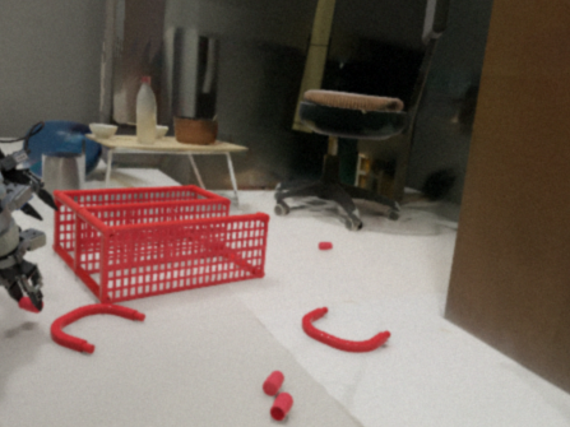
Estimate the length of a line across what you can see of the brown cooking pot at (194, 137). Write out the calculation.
Physical size ≈ 17.4 cm
Edges: (174, 131), (217, 129)
Size in the image = √((217 − 174)² + (131 − 129)²) = 43 px
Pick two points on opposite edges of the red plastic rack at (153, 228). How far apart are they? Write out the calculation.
Physical size ≈ 60.2 cm
Edges: (52, 247), (266, 239)
Size in the image = √((266 − 52)² + (247 − 239)²) = 214 px
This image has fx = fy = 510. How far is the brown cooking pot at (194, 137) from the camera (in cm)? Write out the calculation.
Depth = focal length × physical size ÷ size in the image = 510 × 17.4 ÷ 43 = 206.4 cm
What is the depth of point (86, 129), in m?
2.484
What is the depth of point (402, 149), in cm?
253.7
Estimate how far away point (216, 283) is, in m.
1.300
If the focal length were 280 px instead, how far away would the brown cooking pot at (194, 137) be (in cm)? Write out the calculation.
Depth = focal length × physical size ÷ size in the image = 280 × 17.4 ÷ 43 = 113.3 cm
